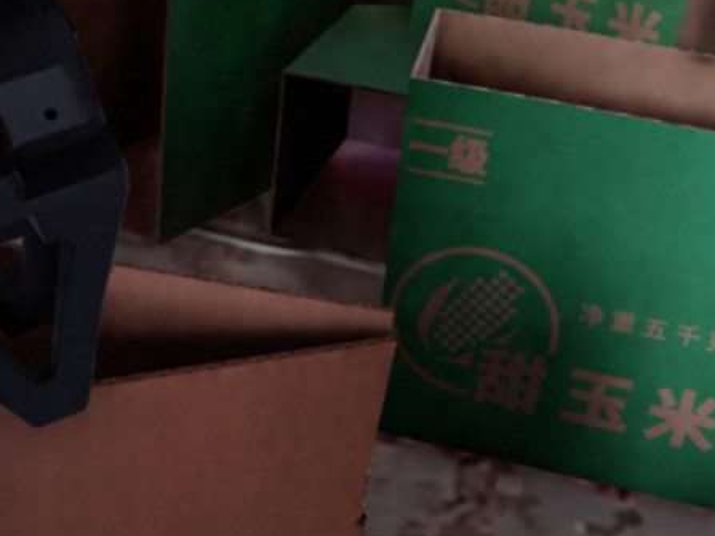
> Measure the green cardboard box at pixel column 555, row 332 to point column 699, row 301, straight line. [centimeters] A rough figure will do.
10
> Distance of point column 669, row 269 relative to point column 567, row 308 in centimeters? A rough figure will do.
7
> Depth to the green cardboard box at pixel column 555, row 332, please. [centimeters] A rough figure will do.
79
> which of point column 323, row 52 and point column 669, row 269 does the camera see from farther away
point column 323, row 52
> is point column 661, row 125 nearer to camera compared to point column 163, row 448
Yes or no?
no
> Camera distance of point column 659, row 255 in centimeters? A rough figure will do.
75
